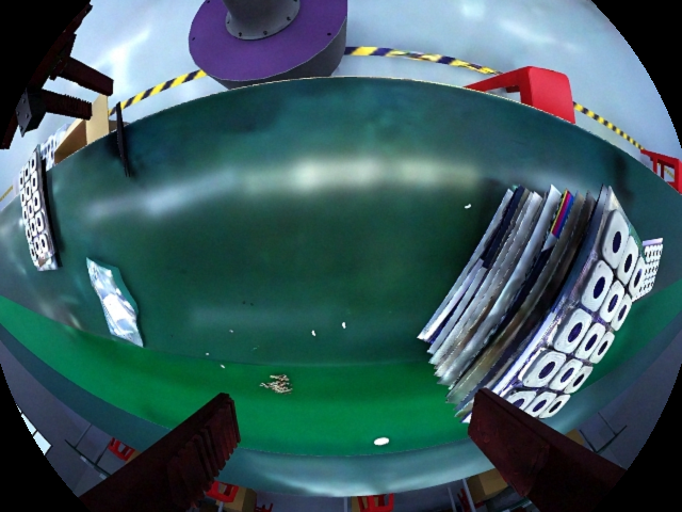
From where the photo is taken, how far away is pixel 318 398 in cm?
34.1

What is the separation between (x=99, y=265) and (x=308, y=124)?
14.67 inches

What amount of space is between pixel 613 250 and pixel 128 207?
1.692 feet

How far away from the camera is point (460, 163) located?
9.12 inches

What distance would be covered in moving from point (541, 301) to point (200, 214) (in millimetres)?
346

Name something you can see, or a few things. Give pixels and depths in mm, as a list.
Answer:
- thin rectangular sheet (503, 297): 196 mm
- plastic bag (108, 275): 250 mm

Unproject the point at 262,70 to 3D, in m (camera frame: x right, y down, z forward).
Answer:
(-0.235, -0.555, 0.568)

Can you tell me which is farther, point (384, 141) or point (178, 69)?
point (178, 69)

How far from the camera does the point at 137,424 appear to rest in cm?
42.2

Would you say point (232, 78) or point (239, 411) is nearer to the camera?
point (239, 411)

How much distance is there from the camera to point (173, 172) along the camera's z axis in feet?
0.76

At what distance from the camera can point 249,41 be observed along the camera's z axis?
1.731 ft

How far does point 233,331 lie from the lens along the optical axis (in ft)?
0.97

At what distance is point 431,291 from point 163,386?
512mm

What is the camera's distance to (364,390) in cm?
33.5

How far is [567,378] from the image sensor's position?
0.14 metres

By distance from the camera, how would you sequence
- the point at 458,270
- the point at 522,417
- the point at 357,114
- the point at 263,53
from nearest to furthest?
1. the point at 522,417
2. the point at 357,114
3. the point at 458,270
4. the point at 263,53

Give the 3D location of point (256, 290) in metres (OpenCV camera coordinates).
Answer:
(-0.100, 0.041, 0.277)
